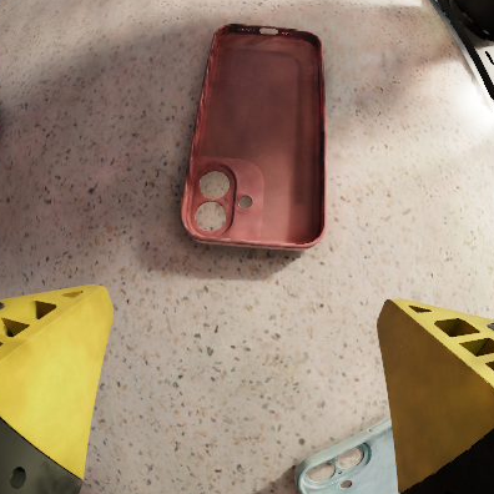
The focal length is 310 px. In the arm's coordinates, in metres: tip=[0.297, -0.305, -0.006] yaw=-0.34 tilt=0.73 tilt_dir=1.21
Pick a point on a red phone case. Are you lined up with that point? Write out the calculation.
Red phone case: pixel (265, 136)
Where the gripper would land if lowered straight down: (244, 306)
Error right in the image ≈ 0.007 m
Error up in the image ≈ 0.094 m
Image right, in the arm's axes = (cos(yaw), sin(yaw)) = (cos(-0.34), sin(-0.34)) = (0.943, -0.333)
Image up, in the arm's axes = (-sin(yaw), cos(yaw)) = (0.333, 0.943)
Move = error right × image right + error up × image up = 0.007 × (0.943, -0.333) + 0.094 × (0.333, 0.943) = (0.038, 0.086) m
Goal = tip + move = (0.297, -0.305) + (0.038, 0.086) = (0.335, -0.219) m
Distance to move = √(0.038² + 0.086²) = 0.094 m
Lined up (within 0.02 m)? 0.094 ≥ 0.02, so no
